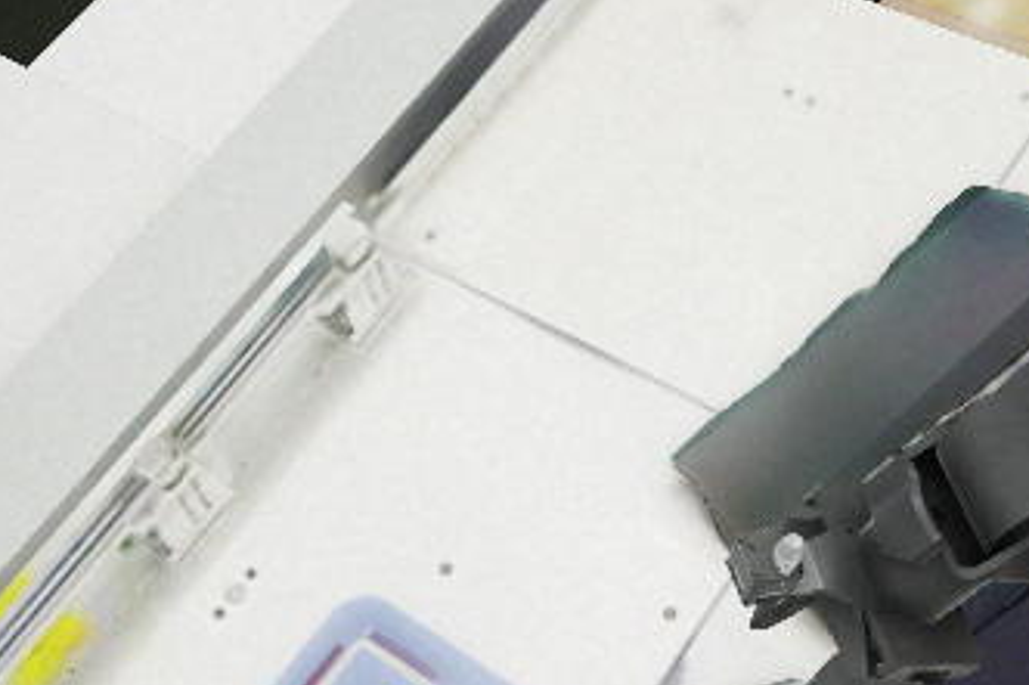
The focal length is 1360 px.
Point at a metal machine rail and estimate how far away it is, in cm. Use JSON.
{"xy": [274, 283], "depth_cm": 94.4}
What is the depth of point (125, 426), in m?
0.896
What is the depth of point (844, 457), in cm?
88.4
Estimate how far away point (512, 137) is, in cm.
105.9
